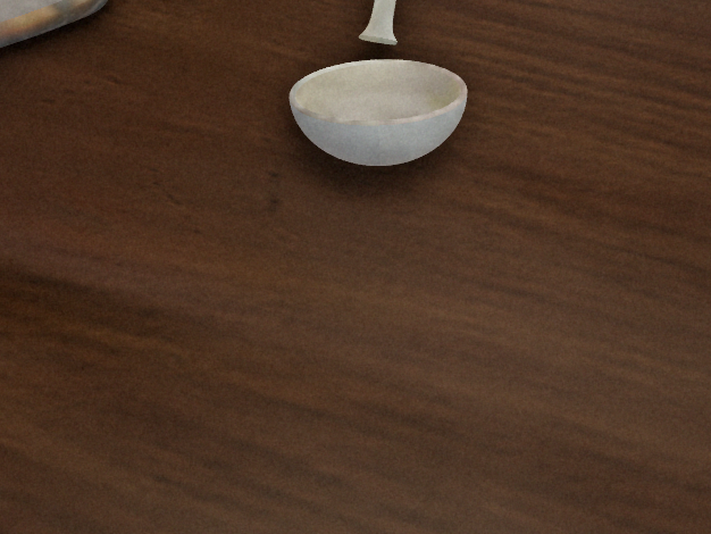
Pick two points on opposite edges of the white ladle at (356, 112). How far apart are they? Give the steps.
Actual span ≈ 4.3 cm
Endpoints: (293, 112), (463, 112)
Span in pixels = 463 - 293 = 170 px
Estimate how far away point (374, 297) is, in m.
0.173
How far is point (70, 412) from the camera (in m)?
0.158
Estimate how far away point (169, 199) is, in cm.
18.4
